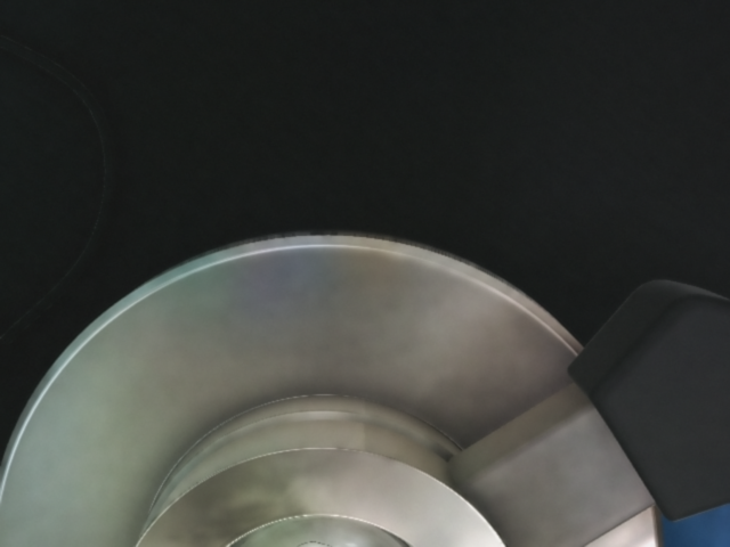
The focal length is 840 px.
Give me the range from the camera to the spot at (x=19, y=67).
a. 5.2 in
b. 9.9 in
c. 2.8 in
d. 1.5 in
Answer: b
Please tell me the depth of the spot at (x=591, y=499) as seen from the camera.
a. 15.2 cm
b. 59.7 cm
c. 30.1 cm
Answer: a
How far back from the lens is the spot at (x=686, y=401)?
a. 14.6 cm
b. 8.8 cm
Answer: a
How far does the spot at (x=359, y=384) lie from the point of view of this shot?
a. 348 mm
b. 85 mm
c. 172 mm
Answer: c
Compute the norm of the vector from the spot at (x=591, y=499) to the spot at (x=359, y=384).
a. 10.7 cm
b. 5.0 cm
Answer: b
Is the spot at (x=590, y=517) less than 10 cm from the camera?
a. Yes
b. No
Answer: b
